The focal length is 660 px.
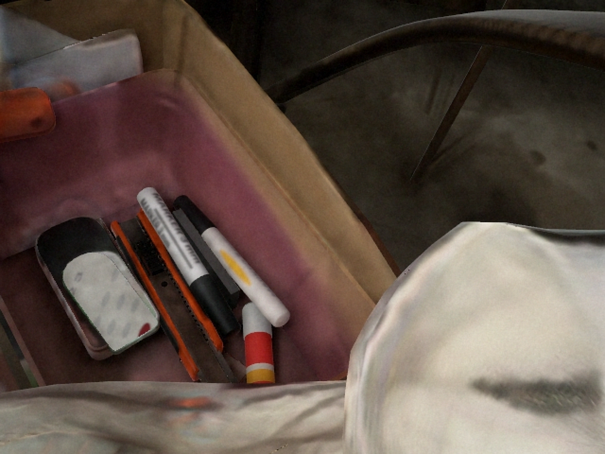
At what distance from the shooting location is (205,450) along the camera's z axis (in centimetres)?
25.5

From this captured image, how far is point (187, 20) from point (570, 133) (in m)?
0.99

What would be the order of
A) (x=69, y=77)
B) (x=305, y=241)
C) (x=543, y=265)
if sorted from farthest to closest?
(x=69, y=77) → (x=305, y=241) → (x=543, y=265)

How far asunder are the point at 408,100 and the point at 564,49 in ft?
3.01

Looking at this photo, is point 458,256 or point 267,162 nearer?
point 458,256

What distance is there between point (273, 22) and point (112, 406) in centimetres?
114.3

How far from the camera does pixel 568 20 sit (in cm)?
33.7

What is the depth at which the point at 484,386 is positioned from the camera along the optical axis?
0.625ft

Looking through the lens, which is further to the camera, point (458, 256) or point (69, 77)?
point (69, 77)

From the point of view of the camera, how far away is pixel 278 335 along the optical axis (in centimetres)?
45.6

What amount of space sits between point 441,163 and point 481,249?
3.228 feet

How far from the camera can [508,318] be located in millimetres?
178

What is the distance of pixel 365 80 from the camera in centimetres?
122.7

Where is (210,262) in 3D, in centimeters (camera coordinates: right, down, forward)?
(-6.3, 2.4, 45.3)

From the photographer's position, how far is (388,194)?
42.15 inches

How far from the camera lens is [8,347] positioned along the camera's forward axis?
1.399ft

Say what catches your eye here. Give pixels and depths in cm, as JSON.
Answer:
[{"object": "white black rounded case", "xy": [107, 310], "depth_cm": 42.4}, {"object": "orange utility knife", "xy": [159, 265], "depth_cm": 45.2}, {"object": "brown wicker armchair", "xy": [558, 29], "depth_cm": 31.6}]

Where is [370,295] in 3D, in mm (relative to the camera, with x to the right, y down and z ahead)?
(38, 38, 368)
